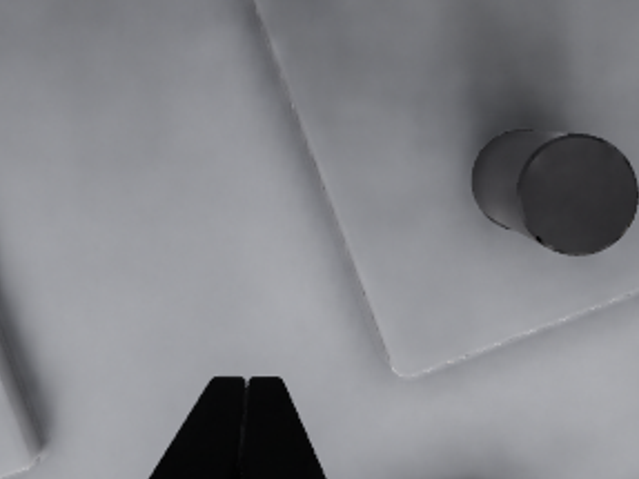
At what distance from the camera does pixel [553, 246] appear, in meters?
Around 0.131 m
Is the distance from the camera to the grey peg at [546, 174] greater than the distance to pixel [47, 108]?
No
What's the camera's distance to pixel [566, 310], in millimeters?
Around 168 mm
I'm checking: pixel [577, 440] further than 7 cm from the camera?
Yes
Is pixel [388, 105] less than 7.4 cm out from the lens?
No
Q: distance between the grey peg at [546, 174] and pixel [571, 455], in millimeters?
Around 75 mm
